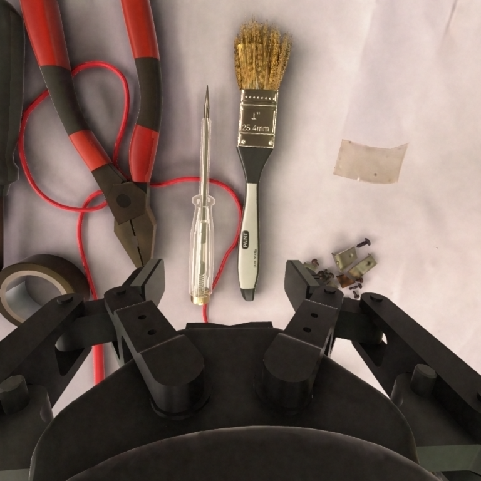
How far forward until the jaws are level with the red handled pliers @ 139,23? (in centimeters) Approx. 3.8 centimeters.
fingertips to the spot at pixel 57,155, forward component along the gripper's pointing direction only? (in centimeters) Close to 5.6 centimeters.
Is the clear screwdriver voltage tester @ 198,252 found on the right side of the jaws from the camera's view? no
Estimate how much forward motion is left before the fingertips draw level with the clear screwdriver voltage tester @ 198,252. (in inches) Approximately 1.3 inches.
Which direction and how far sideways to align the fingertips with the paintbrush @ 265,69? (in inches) I'd say 1.1 inches right.
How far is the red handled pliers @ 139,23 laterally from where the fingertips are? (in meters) About 0.048 meters left.
